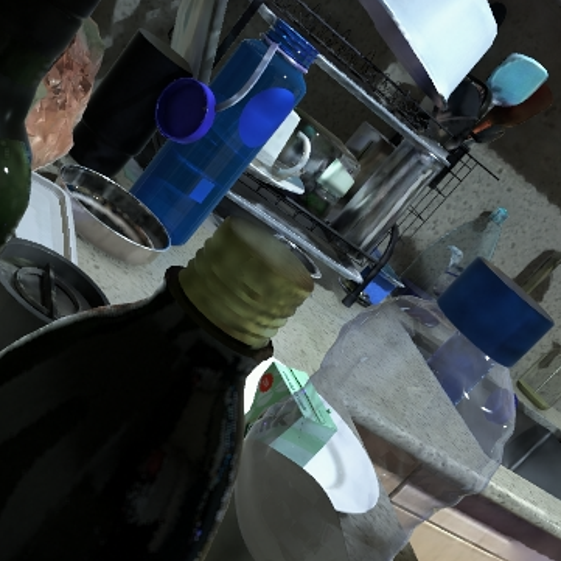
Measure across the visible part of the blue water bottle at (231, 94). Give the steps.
Physical size ≈ 25.6 cm
Edges: (144, 204), (288, 25)
Size in the image = √((288 - 144)² + (204 - 25)²) = 230 px
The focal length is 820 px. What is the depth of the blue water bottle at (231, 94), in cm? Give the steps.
Depth = focal length × physical size / size in the image = 820 × 25.6 / 230 = 91.3 cm
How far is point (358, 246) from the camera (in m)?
1.314
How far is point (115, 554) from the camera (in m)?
0.219
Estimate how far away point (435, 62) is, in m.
1.152
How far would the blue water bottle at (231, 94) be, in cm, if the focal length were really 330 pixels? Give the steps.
Depth = focal length × physical size / size in the image = 330 × 25.6 / 230 = 36.7 cm
